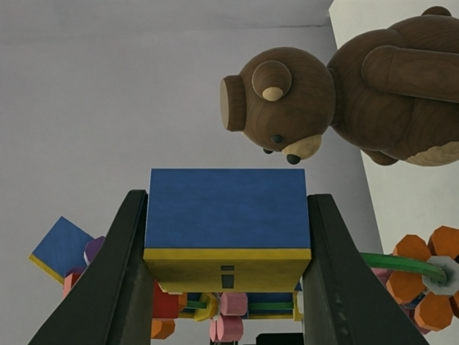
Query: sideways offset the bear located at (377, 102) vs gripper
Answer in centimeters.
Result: 9.5 centimeters to the right, roughly.
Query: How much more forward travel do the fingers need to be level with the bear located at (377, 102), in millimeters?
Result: The bear located at (377, 102) is 158 millimeters ahead.
